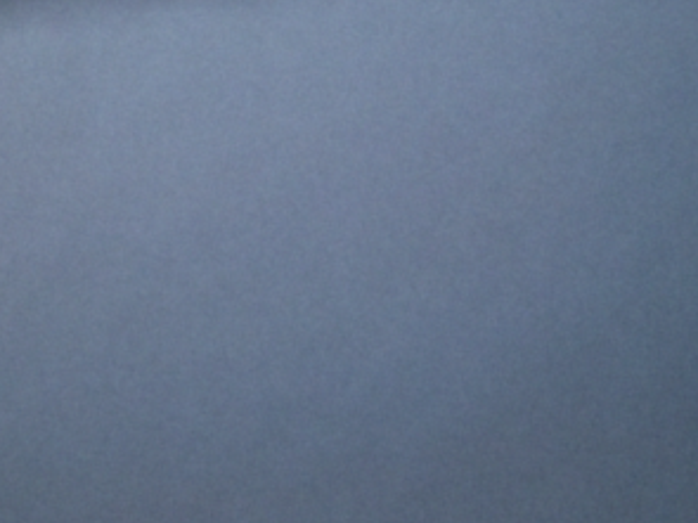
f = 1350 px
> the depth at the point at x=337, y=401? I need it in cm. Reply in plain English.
The camera sees the point at x=337, y=401 at a depth of 42.7 cm.
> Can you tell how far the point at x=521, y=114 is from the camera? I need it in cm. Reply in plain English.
From the look of it, the point at x=521, y=114 is 39.4 cm from the camera.
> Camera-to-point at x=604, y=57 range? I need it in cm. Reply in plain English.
The point at x=604, y=57 lies at roughly 39.1 cm from the camera.
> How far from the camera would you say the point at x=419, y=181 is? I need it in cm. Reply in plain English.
The point at x=419, y=181 appears at a camera distance of 39.7 cm.
